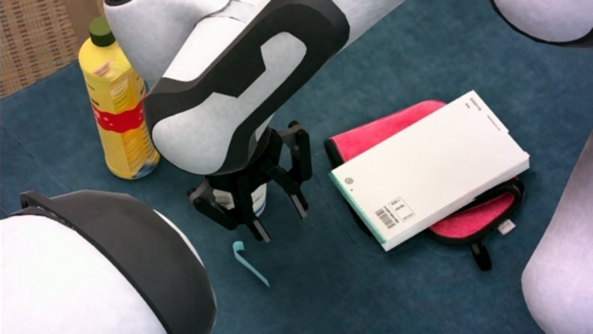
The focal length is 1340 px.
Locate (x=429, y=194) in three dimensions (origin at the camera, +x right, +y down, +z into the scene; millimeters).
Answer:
(146, 30, 1472)

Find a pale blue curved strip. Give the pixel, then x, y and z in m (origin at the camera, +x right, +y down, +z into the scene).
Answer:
(240, 244), at (-0.062, 0.085, 1.474)

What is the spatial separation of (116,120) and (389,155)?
307 millimetres

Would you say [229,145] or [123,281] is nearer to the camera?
[123,281]

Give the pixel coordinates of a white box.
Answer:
[465,127]

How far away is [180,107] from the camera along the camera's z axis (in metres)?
1.065

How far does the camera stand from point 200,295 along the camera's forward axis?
0.651 meters

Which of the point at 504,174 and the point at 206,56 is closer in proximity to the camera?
the point at 206,56

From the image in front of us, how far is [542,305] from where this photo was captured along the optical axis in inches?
40.22

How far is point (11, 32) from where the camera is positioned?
231.9 cm

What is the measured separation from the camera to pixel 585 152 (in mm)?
1007

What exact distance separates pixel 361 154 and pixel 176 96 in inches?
18.85

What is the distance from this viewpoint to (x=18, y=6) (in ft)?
7.474

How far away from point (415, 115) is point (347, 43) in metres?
0.597

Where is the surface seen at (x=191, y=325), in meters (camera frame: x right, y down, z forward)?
(-0.051, 0.077, 0.649)

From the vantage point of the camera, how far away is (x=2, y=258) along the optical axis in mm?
639

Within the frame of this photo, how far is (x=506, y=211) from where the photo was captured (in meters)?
1.484

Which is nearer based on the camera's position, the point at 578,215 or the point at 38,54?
the point at 578,215

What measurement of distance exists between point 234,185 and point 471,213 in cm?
30.9
